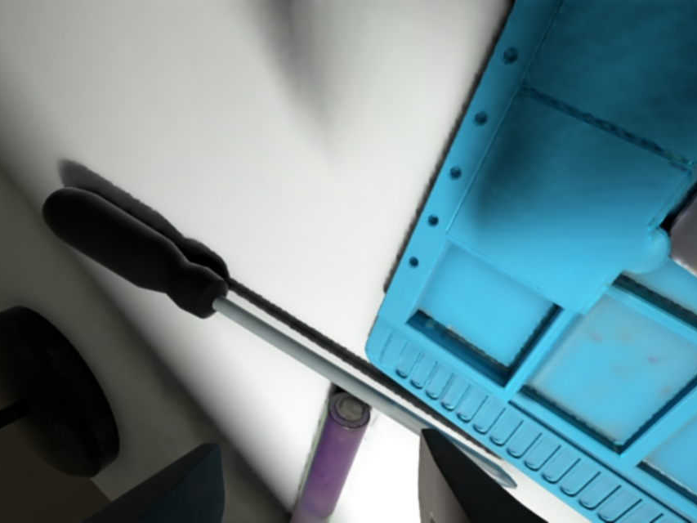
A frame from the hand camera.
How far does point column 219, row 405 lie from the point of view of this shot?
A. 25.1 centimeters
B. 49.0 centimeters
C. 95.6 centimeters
A
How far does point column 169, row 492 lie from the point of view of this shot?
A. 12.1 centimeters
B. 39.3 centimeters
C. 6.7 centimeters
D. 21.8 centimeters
C
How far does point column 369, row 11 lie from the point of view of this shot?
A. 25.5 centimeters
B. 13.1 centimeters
B
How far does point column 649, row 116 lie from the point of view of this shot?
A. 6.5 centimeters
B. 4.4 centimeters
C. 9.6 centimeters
C
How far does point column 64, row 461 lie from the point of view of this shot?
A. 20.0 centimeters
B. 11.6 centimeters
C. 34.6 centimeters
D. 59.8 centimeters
C
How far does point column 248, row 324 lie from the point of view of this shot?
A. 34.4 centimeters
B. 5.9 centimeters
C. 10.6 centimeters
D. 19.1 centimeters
D
